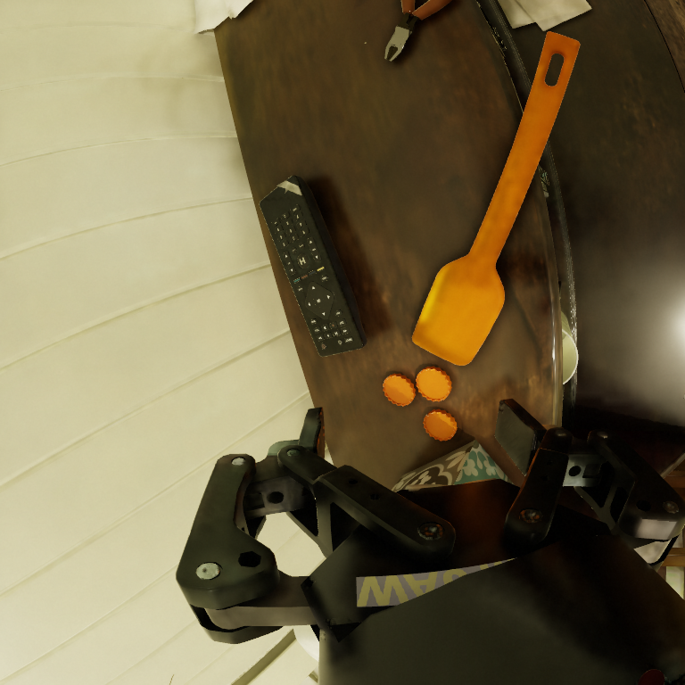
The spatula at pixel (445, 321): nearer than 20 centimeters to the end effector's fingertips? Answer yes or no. Yes.
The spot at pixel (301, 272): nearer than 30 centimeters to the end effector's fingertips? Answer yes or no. Yes.
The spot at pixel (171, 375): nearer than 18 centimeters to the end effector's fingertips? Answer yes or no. No.
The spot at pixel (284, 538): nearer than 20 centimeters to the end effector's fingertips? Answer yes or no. No.
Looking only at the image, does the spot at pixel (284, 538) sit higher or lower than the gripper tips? Lower.
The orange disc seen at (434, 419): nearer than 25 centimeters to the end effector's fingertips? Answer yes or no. Yes.
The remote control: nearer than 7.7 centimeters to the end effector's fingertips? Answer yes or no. No.
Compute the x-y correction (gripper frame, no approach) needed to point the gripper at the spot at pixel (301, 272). 7.3 centimeters to the left, 6.6 centimeters up.
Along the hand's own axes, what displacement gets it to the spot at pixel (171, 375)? 19.6 centimeters to the left, 2.4 centimeters down, 11.9 centimeters forward.
